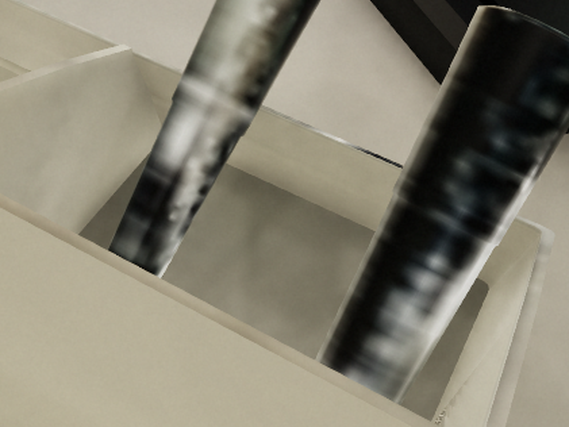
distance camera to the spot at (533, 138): 229 millimetres
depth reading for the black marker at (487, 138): 228 millimetres
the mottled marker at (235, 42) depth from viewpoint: 243 millimetres
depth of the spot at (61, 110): 243 millimetres
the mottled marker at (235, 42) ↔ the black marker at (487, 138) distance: 56 millimetres
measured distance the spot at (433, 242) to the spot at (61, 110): 82 millimetres
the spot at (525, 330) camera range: 199 millimetres
